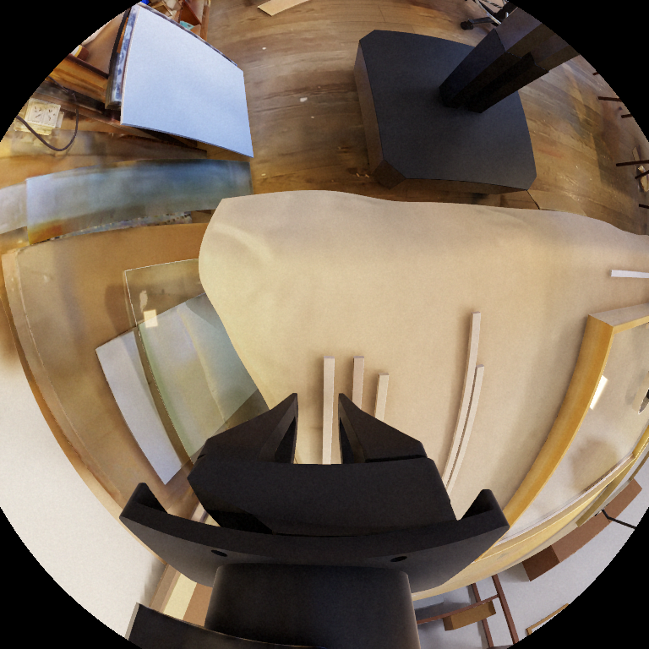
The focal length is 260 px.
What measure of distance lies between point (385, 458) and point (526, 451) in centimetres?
25.1

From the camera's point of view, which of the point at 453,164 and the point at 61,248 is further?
the point at 453,164

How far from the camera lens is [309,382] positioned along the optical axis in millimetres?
151

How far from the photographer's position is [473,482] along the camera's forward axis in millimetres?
198

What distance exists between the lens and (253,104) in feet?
2.37

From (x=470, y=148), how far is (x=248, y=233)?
2.768 ft

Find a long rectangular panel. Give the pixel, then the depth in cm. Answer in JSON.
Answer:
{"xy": [134, 179], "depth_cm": 45.2}

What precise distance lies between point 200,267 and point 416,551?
0.512 feet

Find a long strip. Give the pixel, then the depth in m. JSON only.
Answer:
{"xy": [476, 320], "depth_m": 0.133}

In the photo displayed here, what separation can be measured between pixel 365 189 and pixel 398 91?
39.4 centimetres

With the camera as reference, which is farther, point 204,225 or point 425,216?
point 204,225

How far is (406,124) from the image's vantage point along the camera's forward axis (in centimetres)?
56.9

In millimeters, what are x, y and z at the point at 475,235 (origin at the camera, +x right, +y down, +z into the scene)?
(88, -52, 125)

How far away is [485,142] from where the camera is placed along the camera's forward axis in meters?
0.57

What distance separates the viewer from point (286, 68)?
2.162 feet

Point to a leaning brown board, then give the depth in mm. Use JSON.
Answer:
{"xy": [35, 357], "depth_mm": 289}

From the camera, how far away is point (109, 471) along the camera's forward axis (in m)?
0.42

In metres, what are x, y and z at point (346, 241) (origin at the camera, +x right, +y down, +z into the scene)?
(0.012, -0.043, 0.127)

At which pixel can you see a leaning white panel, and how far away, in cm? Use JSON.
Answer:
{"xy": [188, 97], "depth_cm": 44.3}

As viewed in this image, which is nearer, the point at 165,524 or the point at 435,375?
the point at 165,524

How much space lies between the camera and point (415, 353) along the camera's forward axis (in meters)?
0.14
